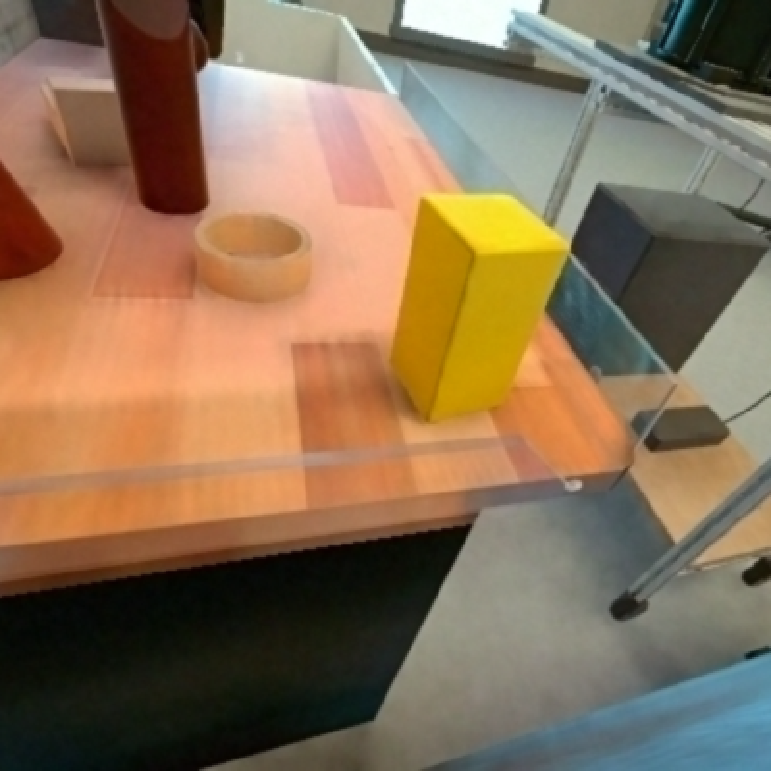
What's the yellow block seen at x=482, y=303's width? Give it in millimeters. Just about 40 mm.
How far should the jaws open to grab the light wooden ring? Give it in millimeters. roughly 38 mm
Roughly how long would you say the yellow block seen at x=482, y=303 is? Give it in millimeters. Probably 65 mm.
Using depth, how far is the brown block seen at x=178, y=182 from the yellow block seen at x=482, y=303? Give it in millimeters. Estimated: 149 mm.
